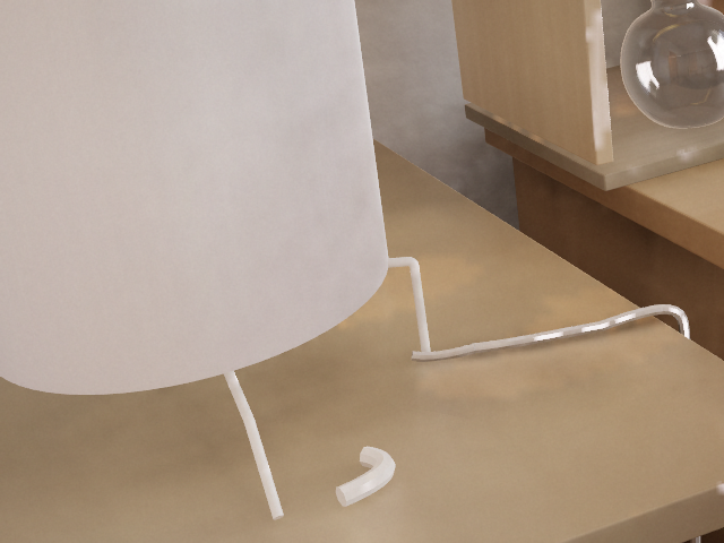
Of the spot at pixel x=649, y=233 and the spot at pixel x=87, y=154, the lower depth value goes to the spot at pixel x=87, y=154.
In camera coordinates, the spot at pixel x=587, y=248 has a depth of one hundred thirty-three centimetres.
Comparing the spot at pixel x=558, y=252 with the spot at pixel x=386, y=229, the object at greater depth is the spot at pixel x=558, y=252.
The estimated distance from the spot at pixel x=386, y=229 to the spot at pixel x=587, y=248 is twenty-five centimetres.
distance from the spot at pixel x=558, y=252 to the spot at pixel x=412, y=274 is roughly forty-nine centimetres
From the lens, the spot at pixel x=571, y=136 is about one hundred twenty-two centimetres away.
